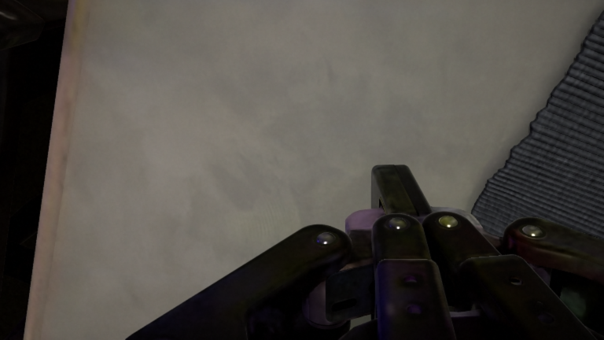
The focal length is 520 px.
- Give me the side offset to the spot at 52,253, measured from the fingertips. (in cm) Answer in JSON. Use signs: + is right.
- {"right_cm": -15.8}
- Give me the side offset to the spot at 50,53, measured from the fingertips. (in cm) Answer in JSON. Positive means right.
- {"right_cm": -25.5}
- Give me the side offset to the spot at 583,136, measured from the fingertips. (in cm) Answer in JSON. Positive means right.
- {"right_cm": 9.3}
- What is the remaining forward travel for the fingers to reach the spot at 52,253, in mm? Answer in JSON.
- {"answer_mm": 80}
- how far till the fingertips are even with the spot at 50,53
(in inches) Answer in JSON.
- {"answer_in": 13.2}
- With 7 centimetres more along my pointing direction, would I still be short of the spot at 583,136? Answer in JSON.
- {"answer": false}
